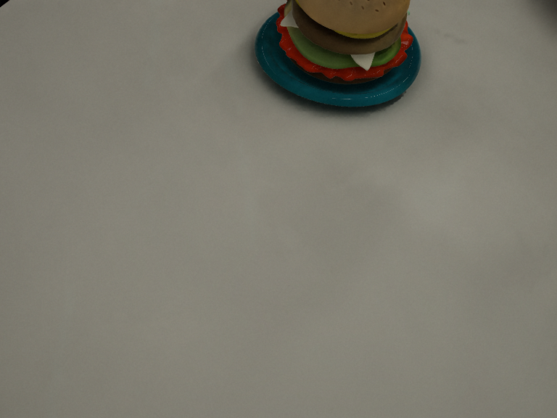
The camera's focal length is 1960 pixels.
What's the distance to pixel 389,169 from the camera position, in millimetres? Leave out the unit. -> 1107
What's the distance to pixel 73,64 from the camera position, in millimetres? Leave out the unit. -> 1145
distance camera pixel 225,51
(Unit: millimetres) Leave out the unit. -> 1164
